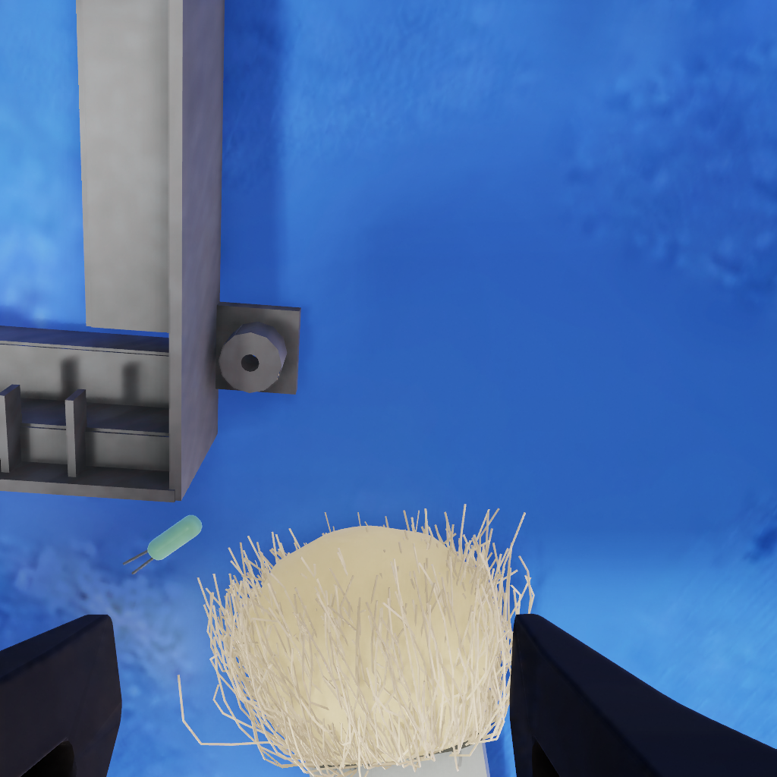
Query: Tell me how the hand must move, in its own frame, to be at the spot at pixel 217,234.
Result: 2 centimetres to the left, 4 centimetres up and 6 centimetres forward.
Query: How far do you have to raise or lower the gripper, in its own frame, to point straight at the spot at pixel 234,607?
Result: 2 centimetres down.
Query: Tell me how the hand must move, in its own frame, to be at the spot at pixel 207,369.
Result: 2 centimetres to the left, 2 centimetres up and 5 centimetres forward.
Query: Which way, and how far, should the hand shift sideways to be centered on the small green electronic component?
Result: 3 centimetres to the left.
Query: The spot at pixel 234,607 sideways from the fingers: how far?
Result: 2 centimetres to the left.
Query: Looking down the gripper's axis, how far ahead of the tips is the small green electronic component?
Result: Roughly 5 centimetres.
